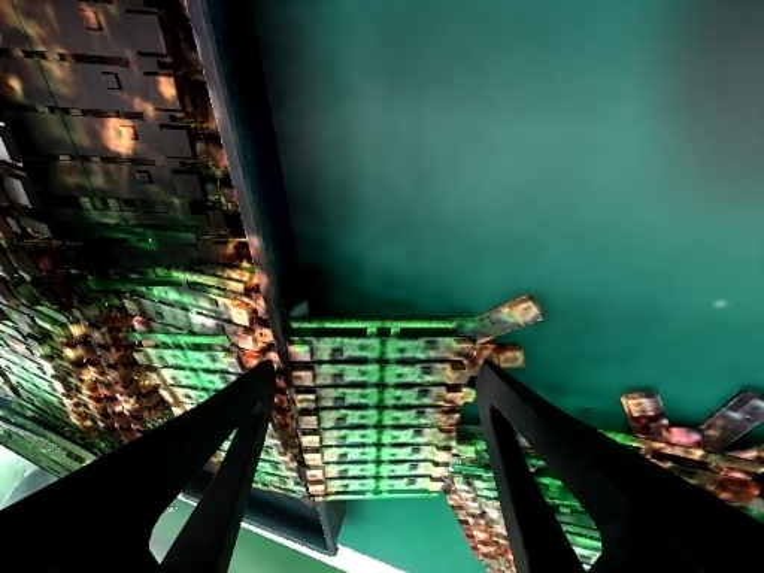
With respect to the gripper tips, the lateral displacement of the spot at (115, 126) is 70 mm to the left.
The gap between the jaw tips and the spot at (434, 236) is about 54 mm.
The distance from the fingertips to the spot at (132, 138) is 103 mm.
In image space, the end effector points at the spot at (115, 126) after moving up.
The fingertips would draw even with the spot at (115, 126) after a forward move of 10 mm.
